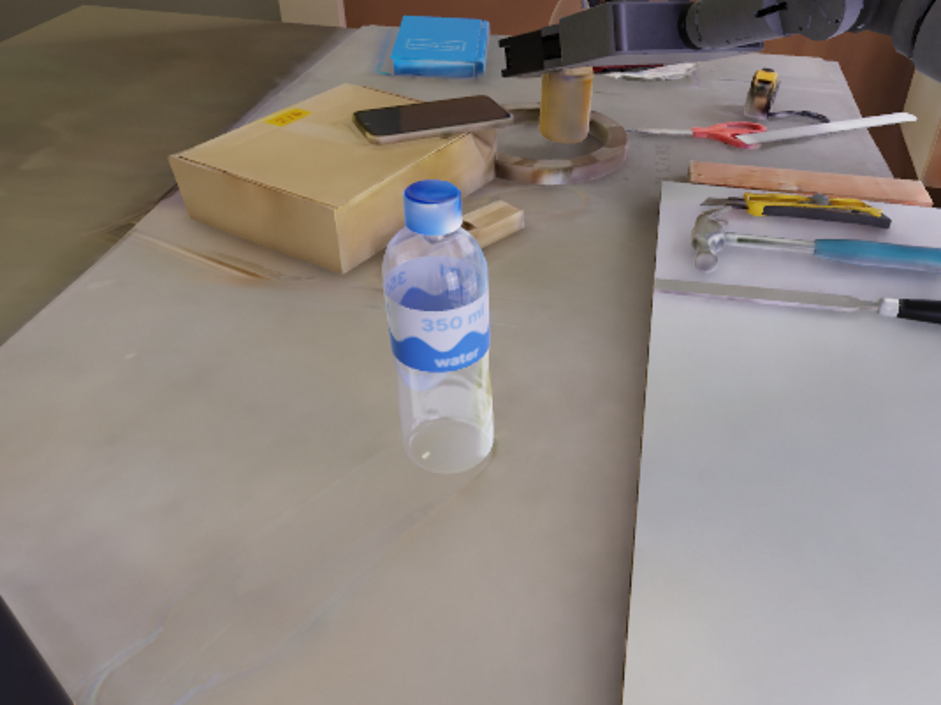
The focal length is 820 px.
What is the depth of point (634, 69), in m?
0.953
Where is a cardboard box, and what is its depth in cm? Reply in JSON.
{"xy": [350, 206], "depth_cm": 75.2}
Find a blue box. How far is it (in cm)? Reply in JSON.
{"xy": [442, 41], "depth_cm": 126.3}
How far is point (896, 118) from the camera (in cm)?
119.4
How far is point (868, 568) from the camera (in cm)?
50.1
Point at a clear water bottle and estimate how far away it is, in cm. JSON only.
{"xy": [440, 419], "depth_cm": 53.6}
